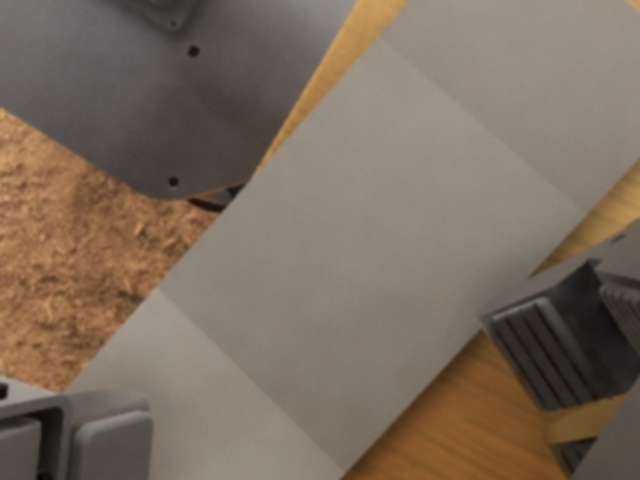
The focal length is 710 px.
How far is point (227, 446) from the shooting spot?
169 mm

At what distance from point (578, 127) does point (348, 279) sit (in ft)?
0.20

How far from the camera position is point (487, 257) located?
160 mm

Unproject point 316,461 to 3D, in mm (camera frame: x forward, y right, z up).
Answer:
(165, -1, -51)

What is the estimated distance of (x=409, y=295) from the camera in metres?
0.16

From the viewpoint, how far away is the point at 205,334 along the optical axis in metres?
0.17

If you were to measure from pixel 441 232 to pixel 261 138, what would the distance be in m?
0.61

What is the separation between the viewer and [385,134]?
0.540 feet

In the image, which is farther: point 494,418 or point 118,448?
point 494,418

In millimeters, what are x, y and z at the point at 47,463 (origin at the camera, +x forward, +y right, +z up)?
(127, -48, -39)

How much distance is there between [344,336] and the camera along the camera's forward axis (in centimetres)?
16.5

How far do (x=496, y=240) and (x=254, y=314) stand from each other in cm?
5.9

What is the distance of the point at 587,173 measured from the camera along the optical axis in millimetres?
157

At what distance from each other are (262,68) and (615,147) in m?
0.64

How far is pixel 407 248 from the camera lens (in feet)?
0.54
